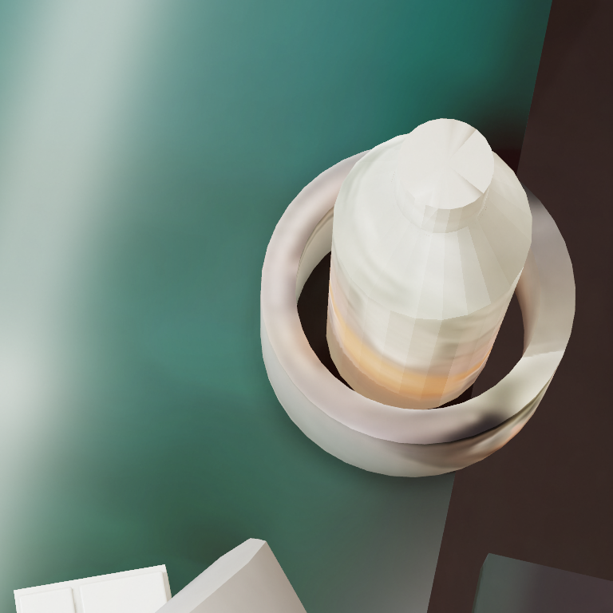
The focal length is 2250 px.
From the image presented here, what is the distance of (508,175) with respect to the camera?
2.127 feet

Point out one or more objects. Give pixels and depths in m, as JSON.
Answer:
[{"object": "plastic bottle", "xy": [396, 350], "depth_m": 0.679}, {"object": "thick round ring", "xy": [433, 451], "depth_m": 0.709}]

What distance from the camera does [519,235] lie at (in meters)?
0.642

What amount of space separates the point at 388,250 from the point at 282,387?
0.110 metres

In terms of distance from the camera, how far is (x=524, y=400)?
703 mm

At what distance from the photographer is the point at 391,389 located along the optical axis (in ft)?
2.379

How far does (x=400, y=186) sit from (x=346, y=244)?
0.140 feet

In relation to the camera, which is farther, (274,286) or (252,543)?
(274,286)

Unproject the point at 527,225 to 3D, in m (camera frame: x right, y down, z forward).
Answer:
(0.064, -0.023, 0.648)

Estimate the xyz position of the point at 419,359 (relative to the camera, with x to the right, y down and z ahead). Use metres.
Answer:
(0.034, 0.016, 0.685)

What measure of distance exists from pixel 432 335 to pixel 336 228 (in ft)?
0.142

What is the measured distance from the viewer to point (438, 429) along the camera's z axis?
2.295 feet

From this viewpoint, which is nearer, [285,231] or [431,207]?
[431,207]

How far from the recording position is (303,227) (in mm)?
718

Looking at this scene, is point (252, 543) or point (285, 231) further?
point (285, 231)

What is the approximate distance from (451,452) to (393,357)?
4.6cm

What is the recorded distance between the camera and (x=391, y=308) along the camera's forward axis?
64.2cm

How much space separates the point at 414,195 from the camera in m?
0.600
